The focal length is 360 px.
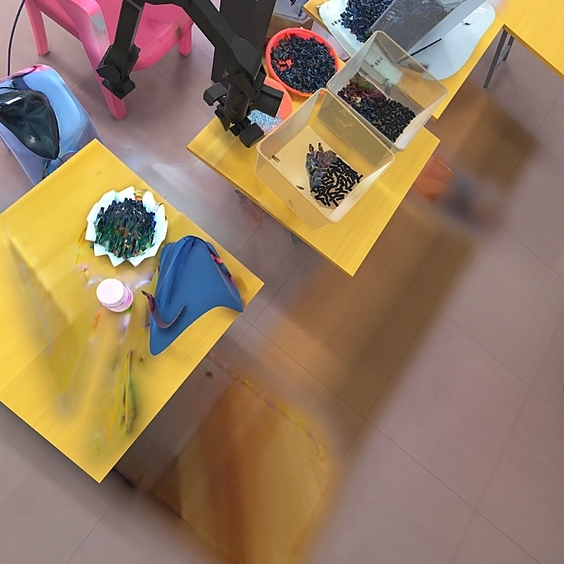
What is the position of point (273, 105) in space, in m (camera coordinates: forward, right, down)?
(0.832, -0.022, -0.421)

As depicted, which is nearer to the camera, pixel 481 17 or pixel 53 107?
pixel 53 107

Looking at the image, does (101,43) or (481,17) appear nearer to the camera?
(101,43)

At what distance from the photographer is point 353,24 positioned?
1.203m

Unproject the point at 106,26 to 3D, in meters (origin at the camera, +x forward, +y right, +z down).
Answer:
(1.150, -0.601, -0.879)

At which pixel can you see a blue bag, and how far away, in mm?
(206, 289), 799 mm

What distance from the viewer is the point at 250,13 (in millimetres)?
1180

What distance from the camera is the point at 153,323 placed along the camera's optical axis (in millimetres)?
811

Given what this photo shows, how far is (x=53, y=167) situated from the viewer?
113.6 centimetres

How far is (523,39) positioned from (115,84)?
1.553m

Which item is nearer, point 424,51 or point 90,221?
point 90,221

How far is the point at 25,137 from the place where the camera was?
37.50 inches

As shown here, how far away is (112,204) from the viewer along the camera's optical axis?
2.831ft

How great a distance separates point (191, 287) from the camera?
79.6 centimetres

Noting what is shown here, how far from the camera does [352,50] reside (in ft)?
3.939

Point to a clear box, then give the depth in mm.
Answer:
[393, 76], 1144 mm

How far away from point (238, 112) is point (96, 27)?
0.573 metres

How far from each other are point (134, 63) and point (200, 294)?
61.6cm

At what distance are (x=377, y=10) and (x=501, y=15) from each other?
2.008ft
